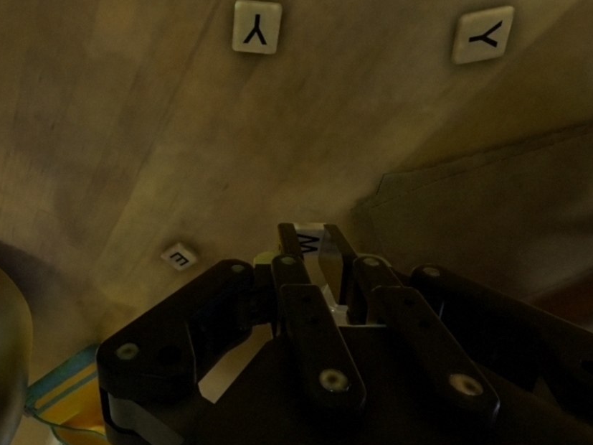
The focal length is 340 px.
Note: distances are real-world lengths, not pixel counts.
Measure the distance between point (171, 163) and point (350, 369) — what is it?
0.145 metres

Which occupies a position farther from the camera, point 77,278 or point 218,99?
point 77,278

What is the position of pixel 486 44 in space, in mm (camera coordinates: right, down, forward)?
(75, -75, 155)

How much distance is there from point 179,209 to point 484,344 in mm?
157

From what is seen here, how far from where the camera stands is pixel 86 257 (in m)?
0.219

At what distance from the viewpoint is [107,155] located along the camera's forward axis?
17.0cm

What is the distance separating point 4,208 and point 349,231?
218mm

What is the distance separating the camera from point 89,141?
16.4 centimetres

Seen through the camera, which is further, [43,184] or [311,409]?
[43,184]

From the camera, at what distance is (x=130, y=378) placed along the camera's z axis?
7.1 centimetres

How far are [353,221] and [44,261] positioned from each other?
0.703 ft

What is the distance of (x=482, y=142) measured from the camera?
19.3 cm

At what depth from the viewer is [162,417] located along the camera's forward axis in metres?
0.072

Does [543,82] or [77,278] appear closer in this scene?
[543,82]

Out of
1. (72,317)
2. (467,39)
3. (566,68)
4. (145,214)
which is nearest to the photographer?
(467,39)

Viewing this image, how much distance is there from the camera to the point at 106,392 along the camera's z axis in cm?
8.0

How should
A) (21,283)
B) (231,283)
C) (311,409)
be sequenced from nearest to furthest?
(311,409) → (231,283) → (21,283)

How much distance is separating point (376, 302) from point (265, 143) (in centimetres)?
10.3

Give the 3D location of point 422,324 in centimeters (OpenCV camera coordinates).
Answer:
(2.9, 2.5, 9.5)

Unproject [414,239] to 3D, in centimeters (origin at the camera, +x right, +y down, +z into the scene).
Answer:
(6.8, 0.9, 23.1)

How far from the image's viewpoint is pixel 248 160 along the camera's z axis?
18.3 centimetres

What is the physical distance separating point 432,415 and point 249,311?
0.198 ft

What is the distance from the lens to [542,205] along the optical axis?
222mm
